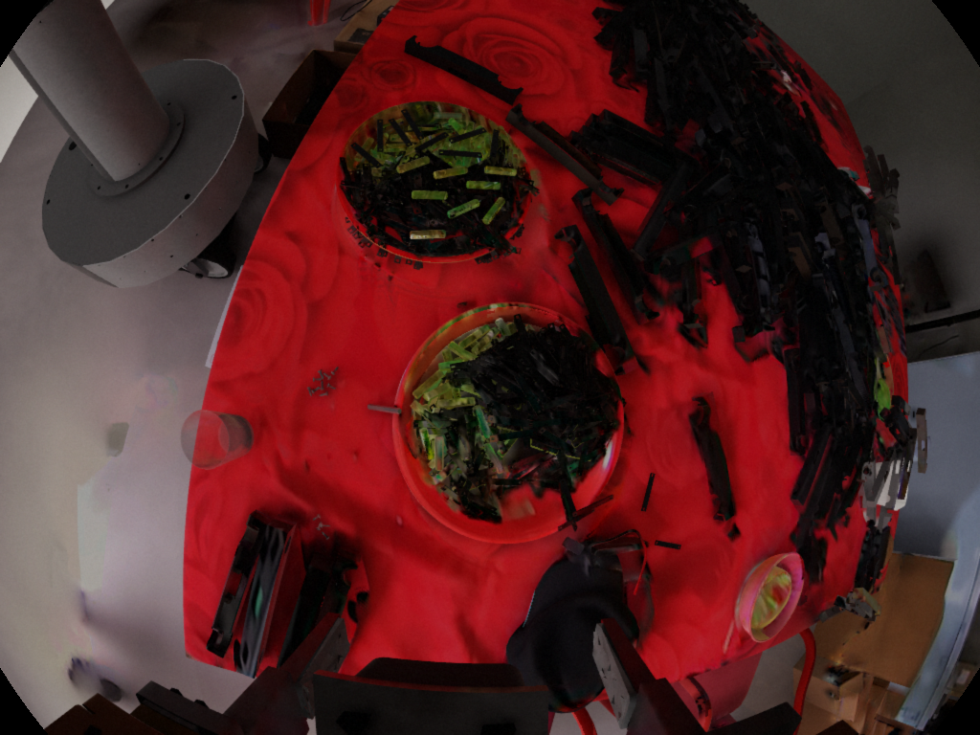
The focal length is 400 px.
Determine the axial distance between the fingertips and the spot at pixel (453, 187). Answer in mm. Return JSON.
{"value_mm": 285}
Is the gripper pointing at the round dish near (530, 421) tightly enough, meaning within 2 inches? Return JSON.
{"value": false}
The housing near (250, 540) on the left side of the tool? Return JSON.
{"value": true}
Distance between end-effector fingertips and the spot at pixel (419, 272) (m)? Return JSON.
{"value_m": 0.394}
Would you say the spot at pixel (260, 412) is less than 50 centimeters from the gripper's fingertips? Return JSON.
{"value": true}
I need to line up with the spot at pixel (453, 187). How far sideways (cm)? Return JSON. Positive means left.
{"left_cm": 3.4}
